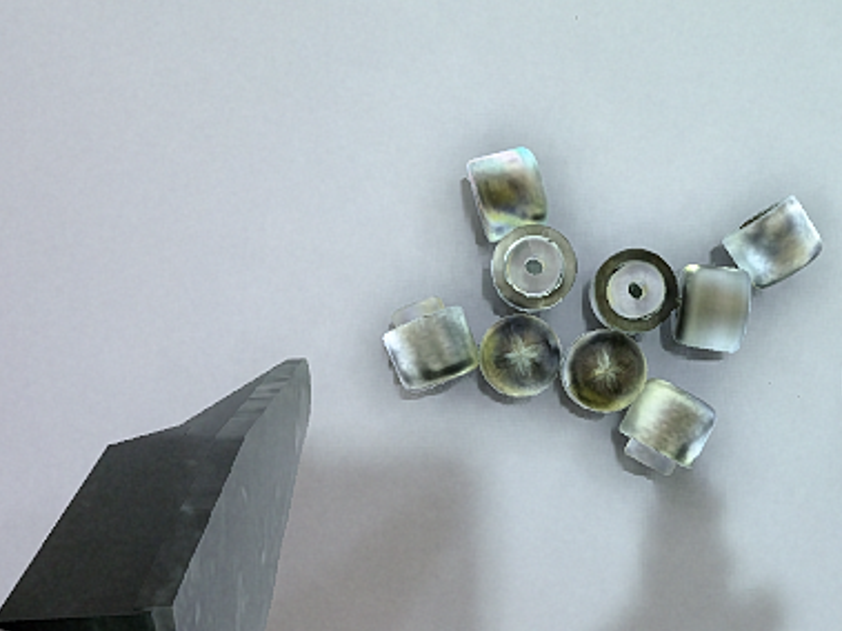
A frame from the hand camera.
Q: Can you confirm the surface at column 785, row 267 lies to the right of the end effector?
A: yes
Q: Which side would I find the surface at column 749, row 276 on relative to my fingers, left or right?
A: right
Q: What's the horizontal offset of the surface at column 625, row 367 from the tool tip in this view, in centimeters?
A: 1.2 centimeters to the right
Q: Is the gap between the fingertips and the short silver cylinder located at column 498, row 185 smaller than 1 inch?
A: no
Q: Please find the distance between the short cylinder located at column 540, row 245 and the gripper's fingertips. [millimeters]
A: 53 millimeters
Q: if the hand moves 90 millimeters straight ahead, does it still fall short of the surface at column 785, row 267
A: no
